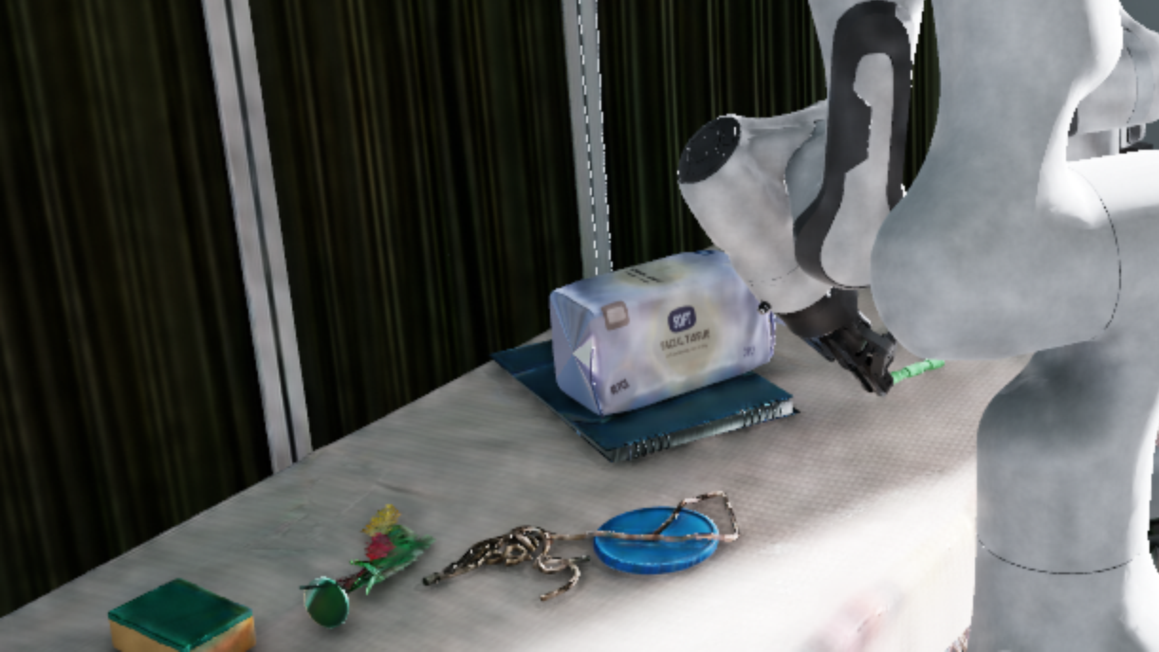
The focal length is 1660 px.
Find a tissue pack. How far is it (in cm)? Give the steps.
Position in the image: (604, 325)
Opposite edges: (644, 263), (682, 394)
Apparent size = sqrt((682 - 644)^2 + (394 - 263)^2) = 136 px
Physical size ≈ 14.0 cm
Distance = focal length * physical size / apparent size = 1660 * 14.0 / 136 = 170.9 cm
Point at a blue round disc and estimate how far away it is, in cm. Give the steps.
Position in the image: (664, 556)
Opposite edges: (595, 554), (709, 556)
Apparent size = sqrt((709 - 595)^2 + (556 - 554)^2) = 114 px
Physical size ≈ 9.4 cm
Distance = focal length * physical size / apparent size = 1660 * 9.4 / 114 = 136.9 cm
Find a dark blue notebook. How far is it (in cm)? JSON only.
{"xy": [636, 431], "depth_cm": 158.7}
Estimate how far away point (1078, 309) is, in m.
0.972
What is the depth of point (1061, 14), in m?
0.969
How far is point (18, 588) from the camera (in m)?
1.617
